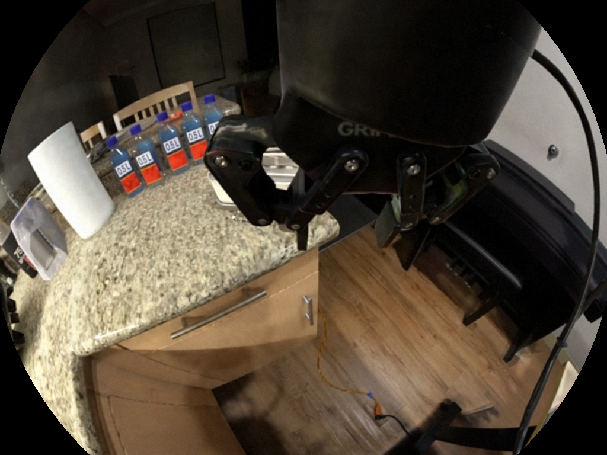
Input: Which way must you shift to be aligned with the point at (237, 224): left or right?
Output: left
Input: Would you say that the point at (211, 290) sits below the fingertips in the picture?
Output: yes
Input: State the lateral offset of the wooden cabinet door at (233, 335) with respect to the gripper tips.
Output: left: 20.5 centimeters
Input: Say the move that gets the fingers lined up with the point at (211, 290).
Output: left: 16.4 centimeters; down: 1.7 centimeters
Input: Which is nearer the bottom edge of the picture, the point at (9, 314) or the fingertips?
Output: the point at (9, 314)
